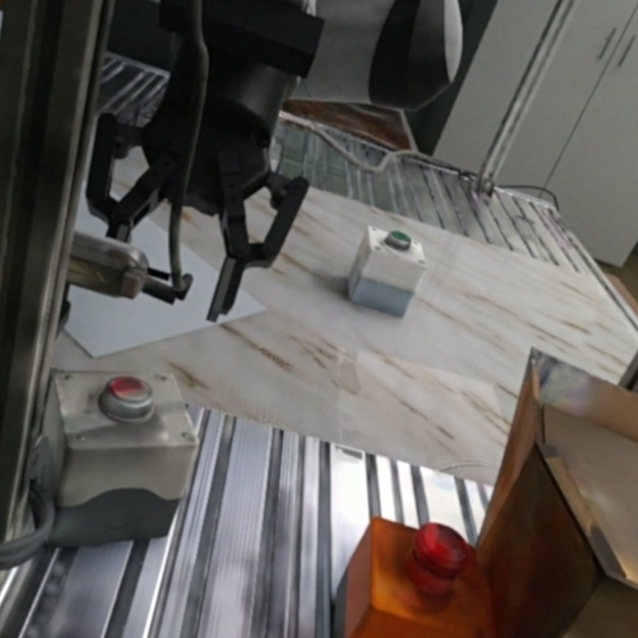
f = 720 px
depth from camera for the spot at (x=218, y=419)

57.2cm

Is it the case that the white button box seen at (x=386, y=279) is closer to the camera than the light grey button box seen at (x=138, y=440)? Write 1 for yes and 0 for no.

0

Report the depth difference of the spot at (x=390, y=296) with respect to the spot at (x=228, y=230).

37.1cm

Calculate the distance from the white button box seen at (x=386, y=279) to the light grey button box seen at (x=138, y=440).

45.2cm

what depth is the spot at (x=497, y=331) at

88.7cm

